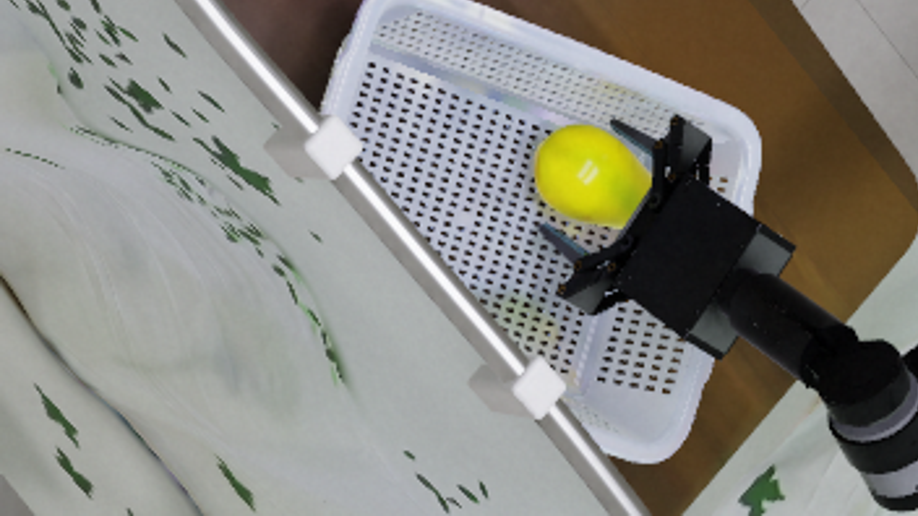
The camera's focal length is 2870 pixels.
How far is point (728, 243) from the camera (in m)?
1.91
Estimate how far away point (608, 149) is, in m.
2.05
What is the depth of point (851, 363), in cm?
180.4
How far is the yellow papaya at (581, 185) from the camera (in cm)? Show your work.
True span ~ 6.7 cm
Edge pixels: (563, 213), (615, 135)
Span in pixels = sqrt((615 - 563)**2 + (213 - 135)**2) = 94 px
Distance = focal length * true span / span in pixels = 2870 * 6.7 / 94 = 204.6 cm
